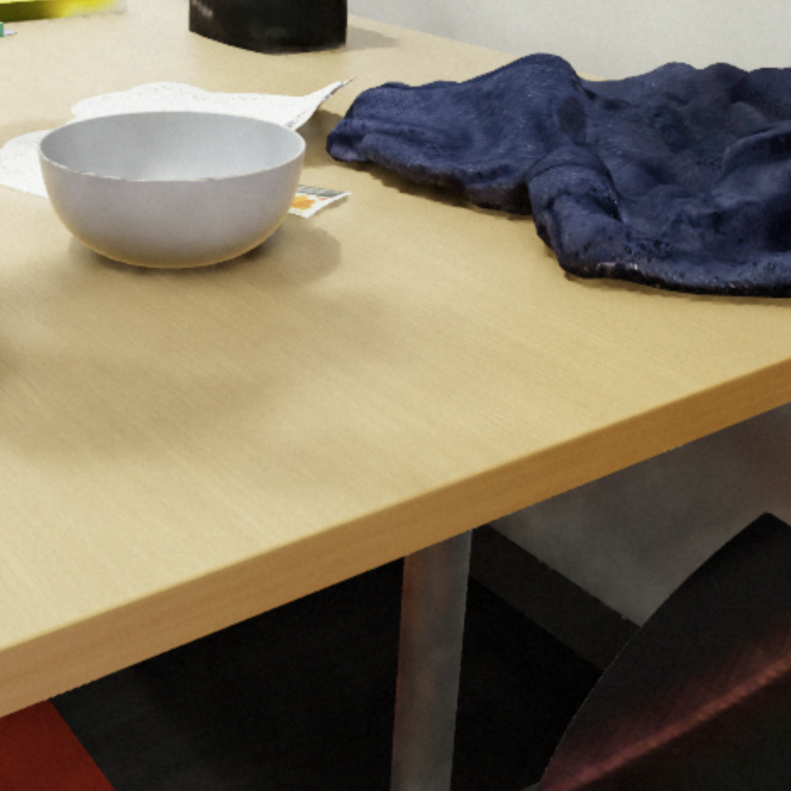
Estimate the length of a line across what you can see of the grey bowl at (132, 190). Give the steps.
True size ≈ 15.5 cm
Opposite edges: (45, 188), (298, 188)
Apparent size = 298 − 45 = 253 px
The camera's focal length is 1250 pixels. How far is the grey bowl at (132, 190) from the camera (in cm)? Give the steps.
Distance from the camera = focal length × true size ÷ apparent size = 1250 × 15.5 ÷ 253 = 76.6 cm
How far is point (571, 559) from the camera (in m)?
1.582
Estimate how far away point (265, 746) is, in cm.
143.7
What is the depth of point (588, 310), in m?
0.727
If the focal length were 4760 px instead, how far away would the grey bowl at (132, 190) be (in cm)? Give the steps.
Distance from the camera = focal length × true size ÷ apparent size = 4760 × 15.5 ÷ 253 = 291.6 cm
